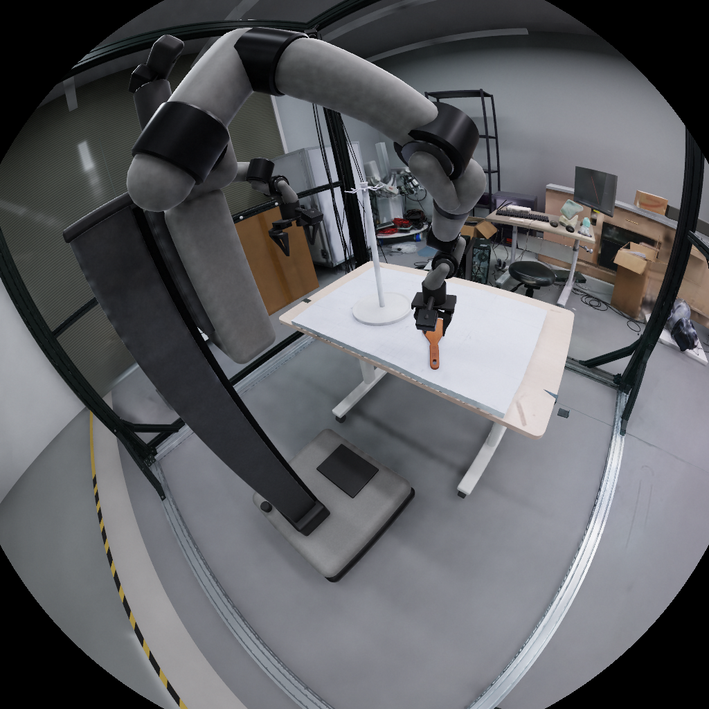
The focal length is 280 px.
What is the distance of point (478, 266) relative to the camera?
2.083m

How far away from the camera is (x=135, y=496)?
117.4cm

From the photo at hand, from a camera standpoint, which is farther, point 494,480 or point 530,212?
point 530,212

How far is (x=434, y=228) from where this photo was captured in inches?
17.81

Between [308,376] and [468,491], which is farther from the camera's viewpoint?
[308,376]

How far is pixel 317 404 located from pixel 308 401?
2.50 inches

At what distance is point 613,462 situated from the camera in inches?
32.18

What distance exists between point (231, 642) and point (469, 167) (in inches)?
61.55

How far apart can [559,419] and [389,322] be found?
3.481 ft

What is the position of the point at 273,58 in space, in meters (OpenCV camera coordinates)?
(-0.080, -0.292, 0.151)

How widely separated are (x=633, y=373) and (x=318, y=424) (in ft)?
6.024

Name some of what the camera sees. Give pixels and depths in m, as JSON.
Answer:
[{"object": "black stool", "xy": [518, 271], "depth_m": 1.410}, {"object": "white hook stand", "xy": [397, 310], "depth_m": 0.908}]

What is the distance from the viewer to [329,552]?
75.9 centimetres

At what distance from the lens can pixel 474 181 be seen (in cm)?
27.4

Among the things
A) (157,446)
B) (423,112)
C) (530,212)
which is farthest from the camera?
(530,212)

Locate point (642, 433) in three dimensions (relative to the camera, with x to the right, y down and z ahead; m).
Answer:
(1.554, 0.423, 0.866)

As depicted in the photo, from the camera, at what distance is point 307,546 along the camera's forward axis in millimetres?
784

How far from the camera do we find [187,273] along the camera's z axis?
333 mm
